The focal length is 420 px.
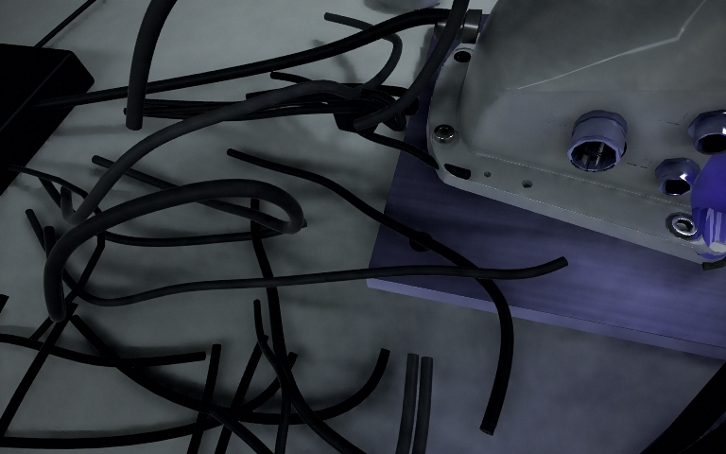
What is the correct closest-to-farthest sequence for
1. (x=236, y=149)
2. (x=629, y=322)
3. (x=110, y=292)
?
(x=629, y=322) → (x=110, y=292) → (x=236, y=149)

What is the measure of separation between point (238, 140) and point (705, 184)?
0.972ft

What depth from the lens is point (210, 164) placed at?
1.056ft

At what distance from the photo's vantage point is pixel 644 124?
19.4cm

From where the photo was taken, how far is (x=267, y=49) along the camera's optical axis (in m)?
0.389

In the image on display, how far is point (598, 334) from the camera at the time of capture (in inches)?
9.05

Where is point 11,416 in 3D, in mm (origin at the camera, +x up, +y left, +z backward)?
(-101, 187, -226)

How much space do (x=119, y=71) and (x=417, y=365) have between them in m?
0.380

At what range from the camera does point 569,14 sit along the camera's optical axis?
0.193 m

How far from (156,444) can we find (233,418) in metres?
0.049

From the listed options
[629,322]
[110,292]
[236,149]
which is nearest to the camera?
[629,322]

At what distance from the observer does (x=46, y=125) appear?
348 millimetres

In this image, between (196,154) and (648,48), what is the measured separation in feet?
0.957

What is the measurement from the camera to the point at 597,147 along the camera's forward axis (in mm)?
208

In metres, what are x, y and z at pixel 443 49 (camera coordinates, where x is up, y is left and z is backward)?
(0.086, -0.039, -0.206)

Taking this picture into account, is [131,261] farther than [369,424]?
Yes

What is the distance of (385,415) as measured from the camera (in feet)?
0.718

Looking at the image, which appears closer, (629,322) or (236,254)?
(629,322)

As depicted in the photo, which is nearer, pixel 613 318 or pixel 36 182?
pixel 613 318

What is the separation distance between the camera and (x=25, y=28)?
0.447m

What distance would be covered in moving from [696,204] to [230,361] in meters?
0.263

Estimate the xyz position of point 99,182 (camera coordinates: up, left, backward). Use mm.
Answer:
(22, 130, -209)

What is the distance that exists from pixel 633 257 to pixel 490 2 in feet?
0.911
